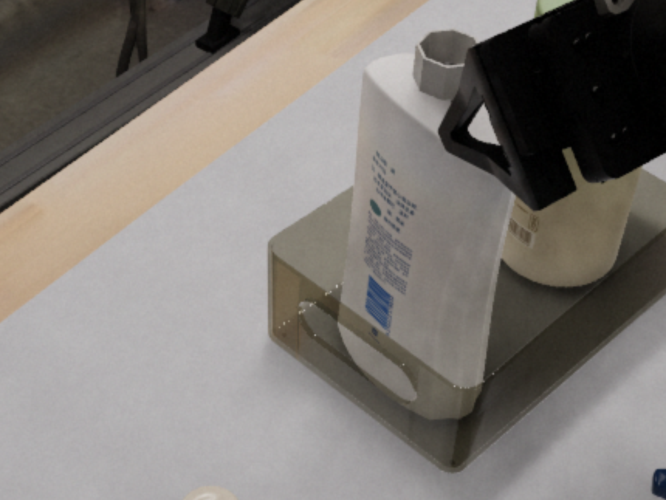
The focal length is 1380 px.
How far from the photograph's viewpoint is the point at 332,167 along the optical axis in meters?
0.921

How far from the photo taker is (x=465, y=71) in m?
0.545

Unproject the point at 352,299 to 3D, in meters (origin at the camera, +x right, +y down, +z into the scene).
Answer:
(0.011, 0.028, 0.769)

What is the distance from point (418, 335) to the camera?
72.7 centimetres

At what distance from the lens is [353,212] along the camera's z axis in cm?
73.9

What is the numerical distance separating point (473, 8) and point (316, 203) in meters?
0.258

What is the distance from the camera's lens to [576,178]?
30.82 inches

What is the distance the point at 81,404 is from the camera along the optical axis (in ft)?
2.508

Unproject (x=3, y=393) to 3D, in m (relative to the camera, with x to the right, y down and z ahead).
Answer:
(-0.183, 0.080, 0.767)

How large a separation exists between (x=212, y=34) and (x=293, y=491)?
1.310 m

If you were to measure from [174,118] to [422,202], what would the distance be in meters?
0.354

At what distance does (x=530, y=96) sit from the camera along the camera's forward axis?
1.726 feet

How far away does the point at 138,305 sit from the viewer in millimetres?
821
